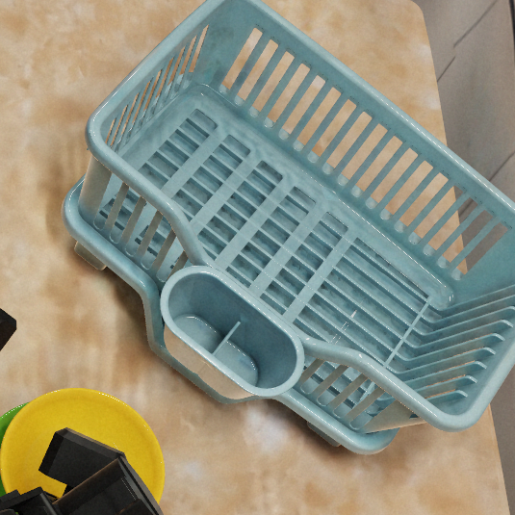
What's the biggest dimension of the blue cutlery cup (m)?
Answer: Around 0.15 m.
How far are the blue dishrack at pixel (316, 237) and the blue cutlery cup at pixel (214, 360) from each other (m)?
Answer: Around 0.28 m.
Compute the depth of the blue dishrack at pixel (316, 237) in camera coordinates. In m, please.
Answer: Around 1.42 m.
